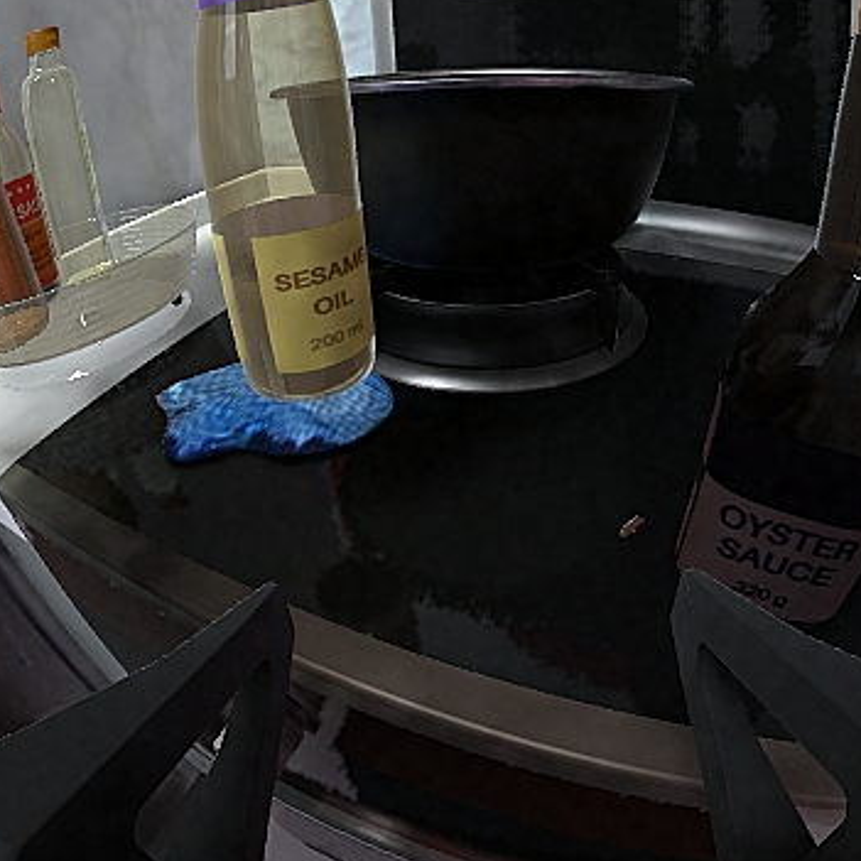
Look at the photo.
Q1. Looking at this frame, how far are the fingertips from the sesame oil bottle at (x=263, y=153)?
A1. 128 millimeters.

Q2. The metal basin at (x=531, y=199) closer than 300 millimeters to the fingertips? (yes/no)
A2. Yes.

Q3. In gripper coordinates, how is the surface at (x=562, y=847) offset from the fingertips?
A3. Right by 44 millimeters, down by 201 millimeters, forward by 24 millimeters.

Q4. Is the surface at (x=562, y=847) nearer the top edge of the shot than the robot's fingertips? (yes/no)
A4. No.

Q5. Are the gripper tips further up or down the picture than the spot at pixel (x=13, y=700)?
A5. Up.

